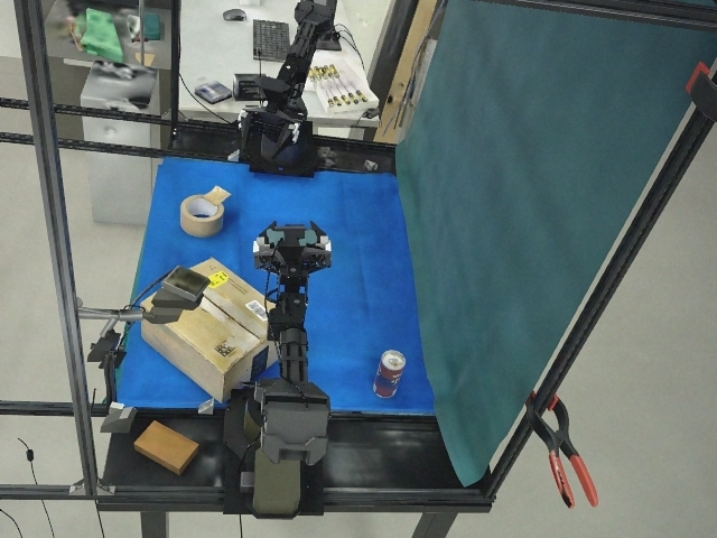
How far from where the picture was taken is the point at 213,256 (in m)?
1.832

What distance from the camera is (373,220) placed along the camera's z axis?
6.688 ft

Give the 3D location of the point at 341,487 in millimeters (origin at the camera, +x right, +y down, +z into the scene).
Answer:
(-34, 426, 1439)

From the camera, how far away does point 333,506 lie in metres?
1.408

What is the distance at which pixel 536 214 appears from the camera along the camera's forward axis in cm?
128.1

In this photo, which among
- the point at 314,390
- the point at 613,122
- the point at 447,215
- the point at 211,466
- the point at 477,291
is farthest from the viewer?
the point at 447,215

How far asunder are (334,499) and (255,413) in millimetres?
225

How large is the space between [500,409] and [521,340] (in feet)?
0.494

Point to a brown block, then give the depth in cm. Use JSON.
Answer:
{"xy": [163, 451], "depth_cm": 139.8}

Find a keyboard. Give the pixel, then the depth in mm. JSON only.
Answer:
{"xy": [269, 45], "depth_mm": 2654}

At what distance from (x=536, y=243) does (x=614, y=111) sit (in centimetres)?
30.0

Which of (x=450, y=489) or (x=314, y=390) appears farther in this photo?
(x=450, y=489)

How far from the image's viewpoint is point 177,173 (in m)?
2.040

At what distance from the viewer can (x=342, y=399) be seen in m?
1.586

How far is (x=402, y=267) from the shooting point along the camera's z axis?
1.921 m

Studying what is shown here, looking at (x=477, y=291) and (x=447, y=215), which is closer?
(x=477, y=291)

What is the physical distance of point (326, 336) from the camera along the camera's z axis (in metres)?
1.706

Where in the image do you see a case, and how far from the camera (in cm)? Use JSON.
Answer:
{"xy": [216, 93], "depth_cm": 235.5}

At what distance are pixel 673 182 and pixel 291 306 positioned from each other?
2.177 ft

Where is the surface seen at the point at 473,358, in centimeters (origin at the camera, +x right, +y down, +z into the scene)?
(23.6, 18.3, 151.3)
